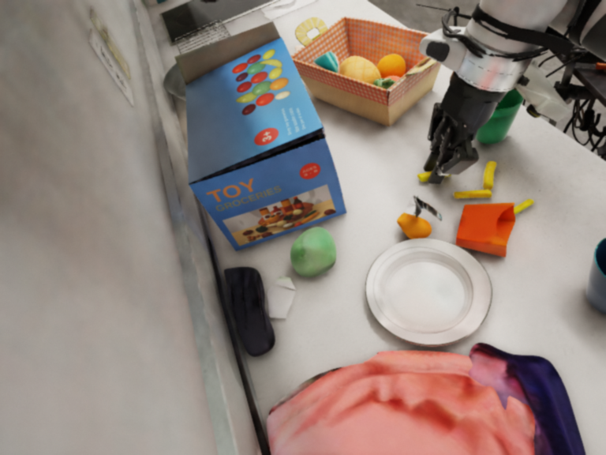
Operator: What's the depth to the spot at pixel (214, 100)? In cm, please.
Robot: 62.9 cm or so.
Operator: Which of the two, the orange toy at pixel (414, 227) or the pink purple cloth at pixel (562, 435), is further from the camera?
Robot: The orange toy sits farther back.
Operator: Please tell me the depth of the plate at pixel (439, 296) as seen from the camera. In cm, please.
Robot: Close to 51.7 cm.
